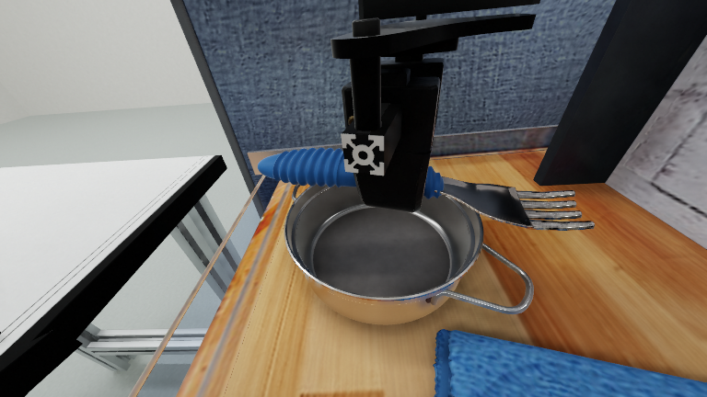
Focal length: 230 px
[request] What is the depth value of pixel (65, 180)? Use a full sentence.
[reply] The distance from the camera to pixel (65, 180) is 26.2 cm.
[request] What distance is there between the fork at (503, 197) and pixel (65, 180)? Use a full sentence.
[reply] The distance of the fork at (503, 197) from pixel (65, 180) is about 41.9 cm.
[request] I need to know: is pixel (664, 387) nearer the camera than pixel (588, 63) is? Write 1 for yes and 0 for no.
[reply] 1
